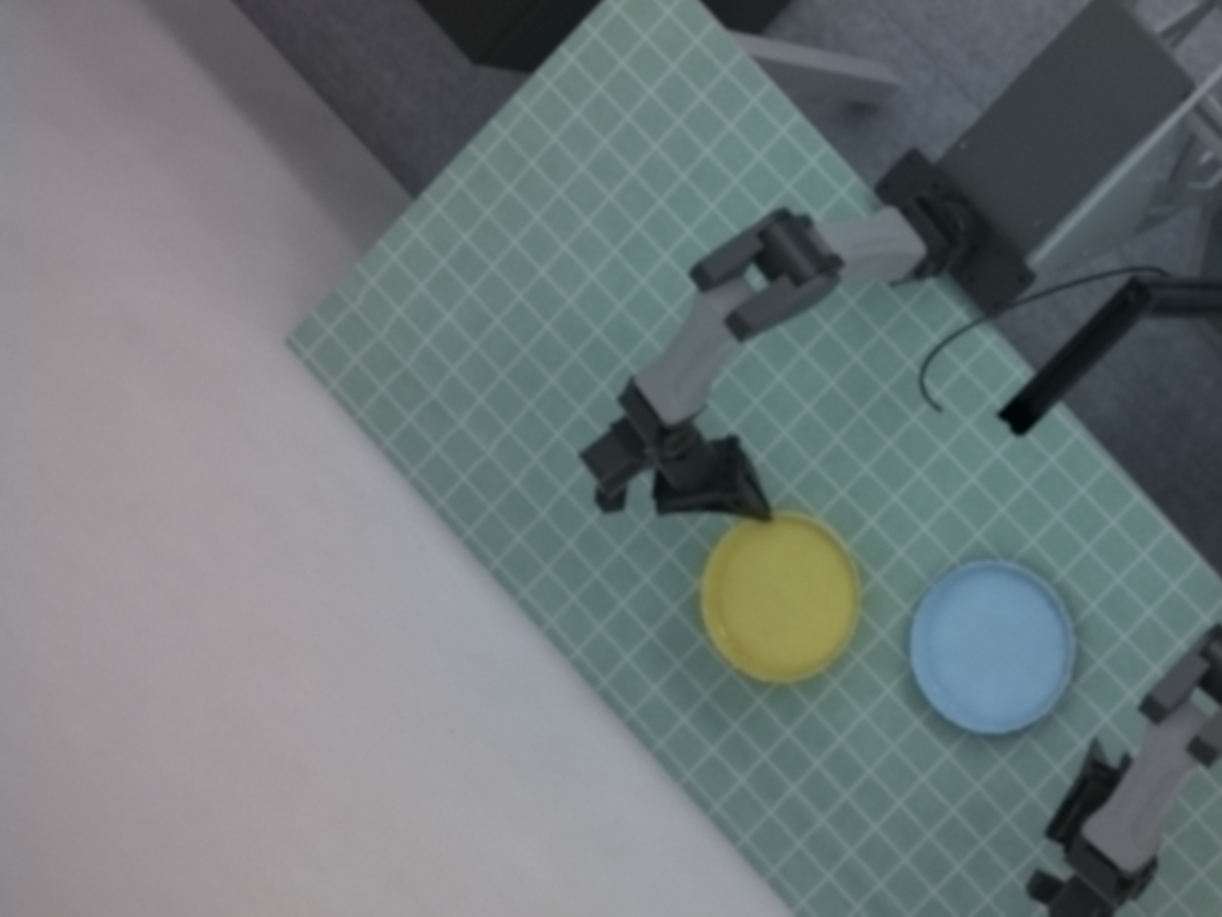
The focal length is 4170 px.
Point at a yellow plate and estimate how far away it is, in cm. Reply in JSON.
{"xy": [776, 618], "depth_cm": 449.1}
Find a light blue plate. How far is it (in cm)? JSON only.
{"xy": [966, 667], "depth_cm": 448.0}
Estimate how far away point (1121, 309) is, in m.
3.917
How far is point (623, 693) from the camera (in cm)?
463.6
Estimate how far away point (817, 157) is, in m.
4.555
